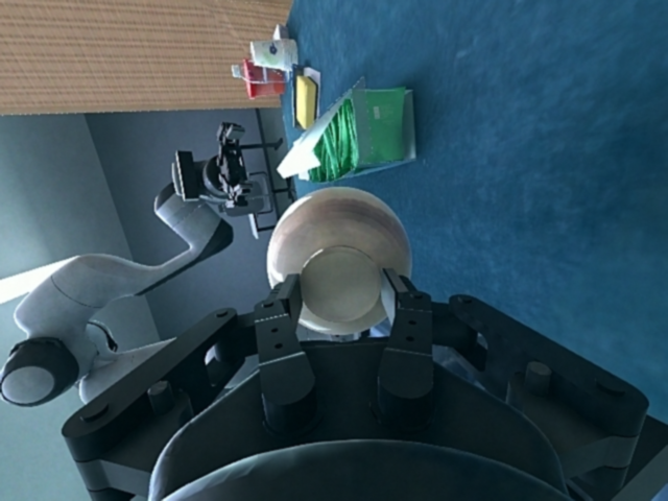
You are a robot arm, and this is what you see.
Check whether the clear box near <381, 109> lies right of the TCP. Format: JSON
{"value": true}
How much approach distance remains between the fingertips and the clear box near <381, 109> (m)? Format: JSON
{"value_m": 0.236}
